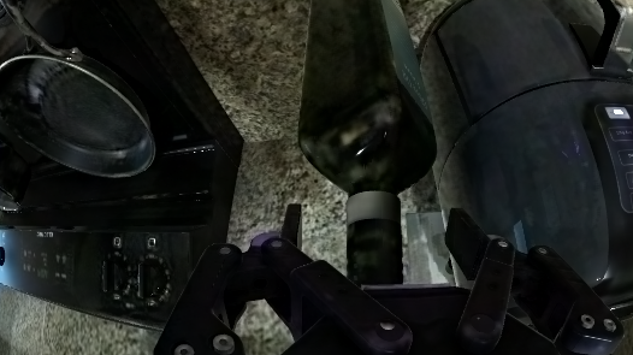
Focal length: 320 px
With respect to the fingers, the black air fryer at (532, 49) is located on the right.
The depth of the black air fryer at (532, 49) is eight inches.
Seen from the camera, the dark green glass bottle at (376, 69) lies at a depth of seven inches.
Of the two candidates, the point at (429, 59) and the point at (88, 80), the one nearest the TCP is the point at (429, 59).
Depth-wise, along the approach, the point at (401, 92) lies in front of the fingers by one inch.
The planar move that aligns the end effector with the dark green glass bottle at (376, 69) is zero inches to the right and three inches up.
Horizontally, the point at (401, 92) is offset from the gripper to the right.
